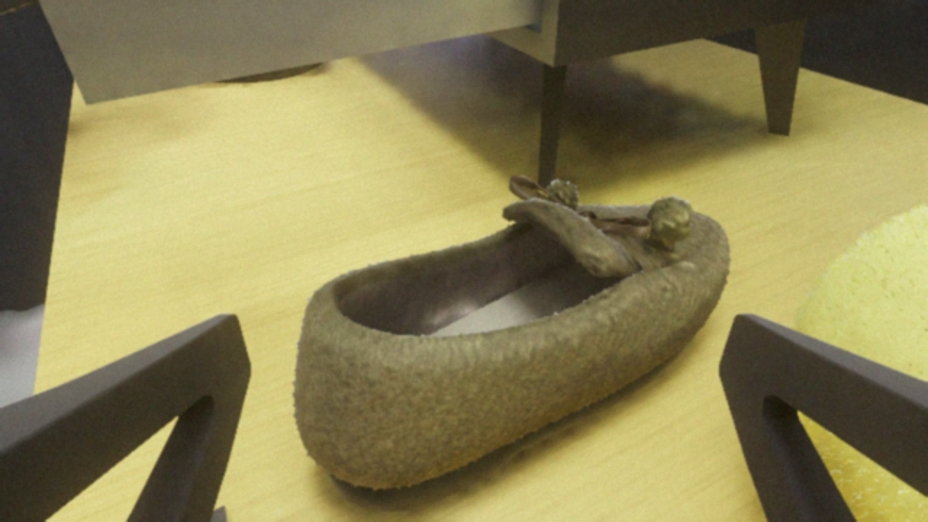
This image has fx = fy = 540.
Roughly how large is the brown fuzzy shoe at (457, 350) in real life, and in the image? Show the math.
True size ~ 18.5 cm
Endpoints: (301, 440), (698, 213)
Size in pixels = sqrt((698 - 301)**2 + (440 - 213)**2) = 457 px
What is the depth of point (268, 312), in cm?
31.3
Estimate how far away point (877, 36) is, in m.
0.65
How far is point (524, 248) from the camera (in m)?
0.28
